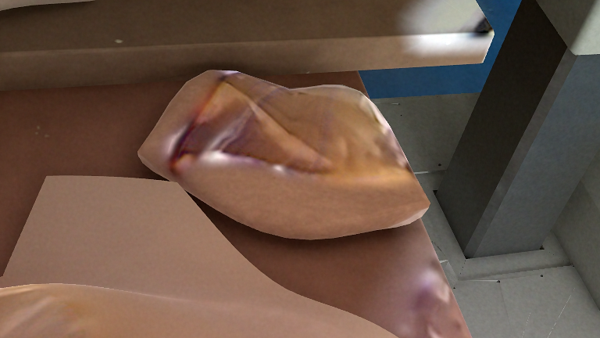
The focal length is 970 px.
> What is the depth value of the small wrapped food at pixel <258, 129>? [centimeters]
62 centimetres.
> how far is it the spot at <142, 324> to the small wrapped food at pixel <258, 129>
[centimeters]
22 centimetres.
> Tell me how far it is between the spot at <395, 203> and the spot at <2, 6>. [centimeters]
28 centimetres.
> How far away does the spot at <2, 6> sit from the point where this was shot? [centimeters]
62 centimetres.
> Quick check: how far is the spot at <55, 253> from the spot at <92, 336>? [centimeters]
12 centimetres.
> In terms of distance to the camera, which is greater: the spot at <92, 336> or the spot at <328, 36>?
The spot at <328, 36>.
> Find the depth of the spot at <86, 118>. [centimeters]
64 centimetres.
